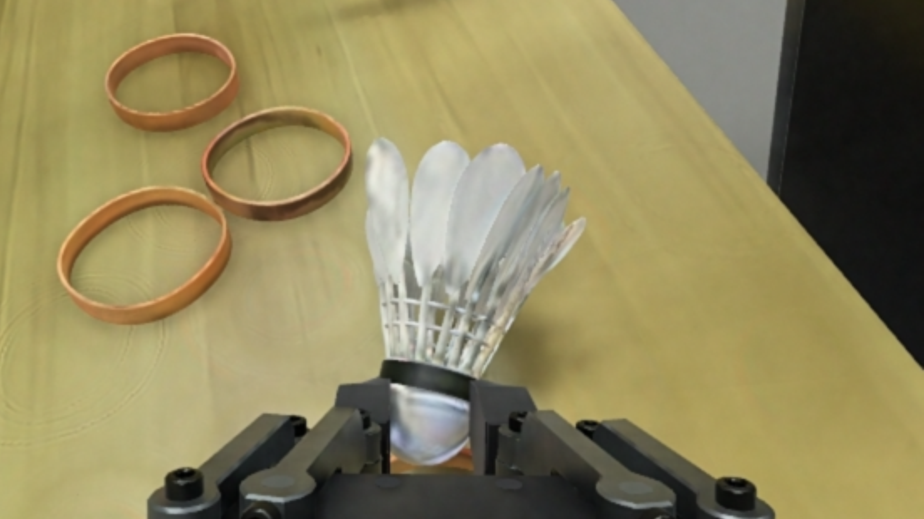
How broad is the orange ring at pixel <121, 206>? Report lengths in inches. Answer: approx. 2.7in
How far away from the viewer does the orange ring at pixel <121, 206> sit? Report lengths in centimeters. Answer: approx. 35.4cm
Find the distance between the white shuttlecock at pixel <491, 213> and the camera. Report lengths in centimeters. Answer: approx. 20.6cm
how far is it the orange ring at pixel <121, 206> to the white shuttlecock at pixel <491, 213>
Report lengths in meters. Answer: approx. 0.207m
